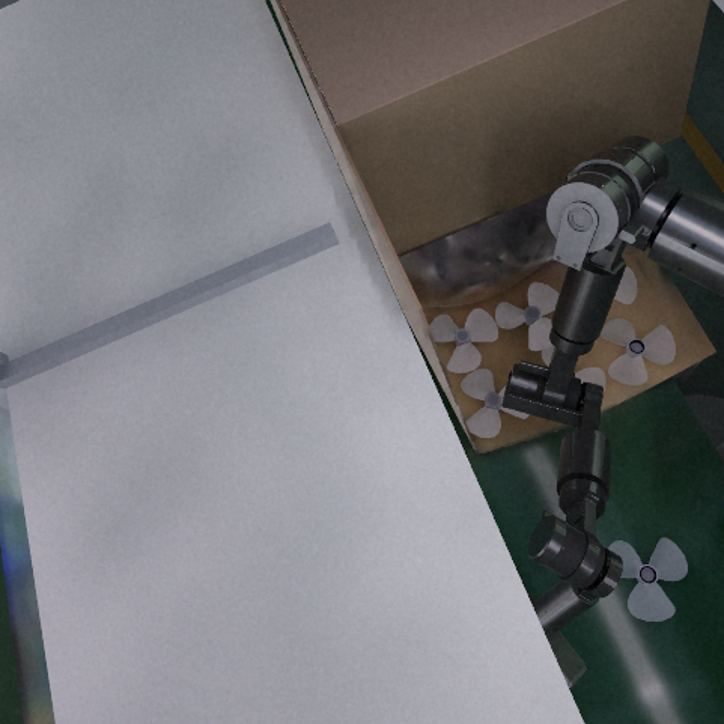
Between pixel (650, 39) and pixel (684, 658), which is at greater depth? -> pixel (684, 658)
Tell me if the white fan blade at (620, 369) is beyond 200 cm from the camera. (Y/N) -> N
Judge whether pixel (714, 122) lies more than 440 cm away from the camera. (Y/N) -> N
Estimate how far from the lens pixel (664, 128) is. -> 100.0 cm
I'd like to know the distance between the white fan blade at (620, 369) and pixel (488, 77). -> 64.0 cm
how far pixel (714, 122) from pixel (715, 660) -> 179.8 cm
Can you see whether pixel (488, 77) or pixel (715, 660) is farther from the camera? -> pixel (715, 660)
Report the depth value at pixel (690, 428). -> 119.7 cm
